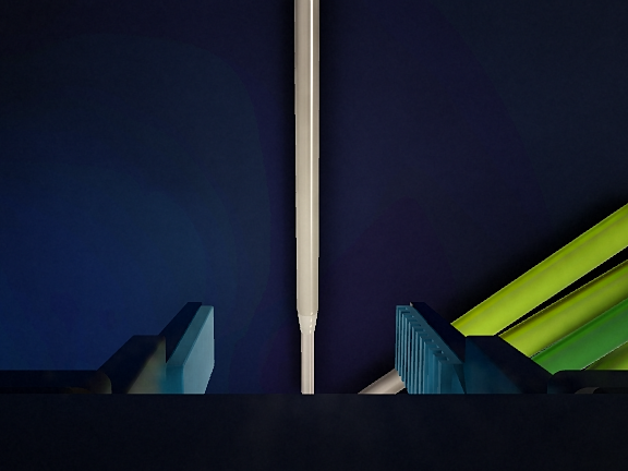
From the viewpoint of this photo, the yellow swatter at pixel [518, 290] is 233 mm away.
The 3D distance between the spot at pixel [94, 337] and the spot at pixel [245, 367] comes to 60 mm.
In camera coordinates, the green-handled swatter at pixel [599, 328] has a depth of 226 mm.
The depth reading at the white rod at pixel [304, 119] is 213 mm.
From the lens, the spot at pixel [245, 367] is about 251 mm away.
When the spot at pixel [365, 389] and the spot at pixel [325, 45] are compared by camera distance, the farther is the spot at pixel [365, 389].
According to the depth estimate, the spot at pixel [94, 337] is 245 mm from the camera.
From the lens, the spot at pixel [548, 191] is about 232 mm away.
